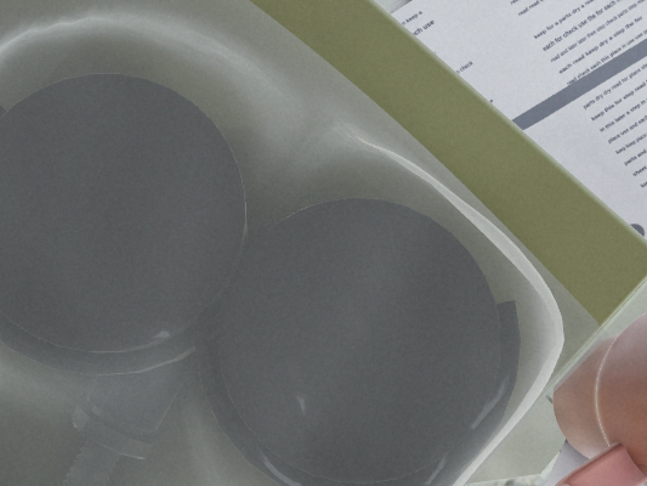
> Tell me how far into the scene point (635, 91) sits, measured from the camera. Use mm. Leave out the unit.
523
> I'd like the distance from the camera to point (374, 50). Use mm. Leave out the unit.
158
> Camera-to-point (470, 150) range? Use mm. Leave out the unit.
157
> Straight-line distance, point (586, 374) to point (470, 150)? Use mm. Leave out the unit.
368
> How far would I have to move to get from point (374, 50) to point (635, 91) in a straight line? Use mm. Leave out the unit.
408
> How far apart are point (639, 237) and point (463, 126) in real space, point to point? Use mm. Leave out the unit.
36
